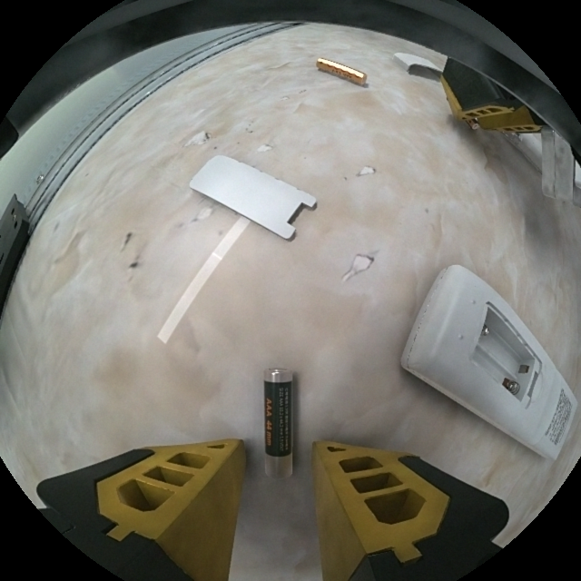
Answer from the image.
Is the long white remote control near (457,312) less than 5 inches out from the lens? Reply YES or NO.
YES
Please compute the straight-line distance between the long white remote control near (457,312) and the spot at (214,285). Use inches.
3.6 inches
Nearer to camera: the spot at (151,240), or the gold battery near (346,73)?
the spot at (151,240)
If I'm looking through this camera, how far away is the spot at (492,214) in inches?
3.9 inches
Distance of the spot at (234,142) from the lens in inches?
4.2 inches
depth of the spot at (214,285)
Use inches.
3.5 inches
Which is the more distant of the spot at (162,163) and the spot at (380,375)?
the spot at (162,163)
